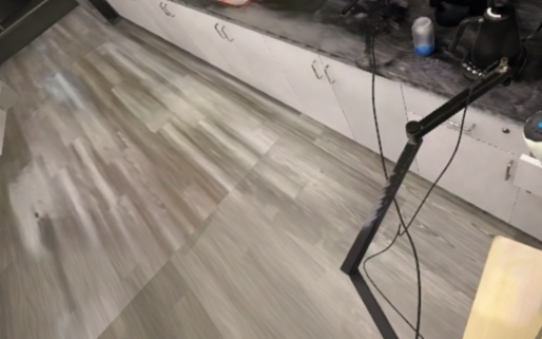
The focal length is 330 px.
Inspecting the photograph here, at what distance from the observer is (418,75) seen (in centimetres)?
104.5

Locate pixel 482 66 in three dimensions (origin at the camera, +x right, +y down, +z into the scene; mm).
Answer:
(656, -317, 906)

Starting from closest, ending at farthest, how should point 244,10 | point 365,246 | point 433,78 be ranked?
point 365,246 < point 433,78 < point 244,10

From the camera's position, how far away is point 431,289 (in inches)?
59.41

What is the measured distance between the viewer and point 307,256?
1861mm

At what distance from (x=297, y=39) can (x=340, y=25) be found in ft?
0.648

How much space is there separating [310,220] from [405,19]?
1.188 m

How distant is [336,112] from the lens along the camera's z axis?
1.792 meters

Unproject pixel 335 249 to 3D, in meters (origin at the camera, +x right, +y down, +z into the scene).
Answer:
(0.379, 0.405, 1.802)

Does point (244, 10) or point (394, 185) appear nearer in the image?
point (394, 185)

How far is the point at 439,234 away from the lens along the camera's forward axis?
1.591 meters

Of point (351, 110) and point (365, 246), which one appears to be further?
point (351, 110)

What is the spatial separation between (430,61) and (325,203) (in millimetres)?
1086

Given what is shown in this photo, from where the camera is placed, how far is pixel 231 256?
208.3 cm

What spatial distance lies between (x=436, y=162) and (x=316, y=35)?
77.6 cm

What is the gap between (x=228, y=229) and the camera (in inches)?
86.01

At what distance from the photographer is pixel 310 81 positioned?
5.615ft
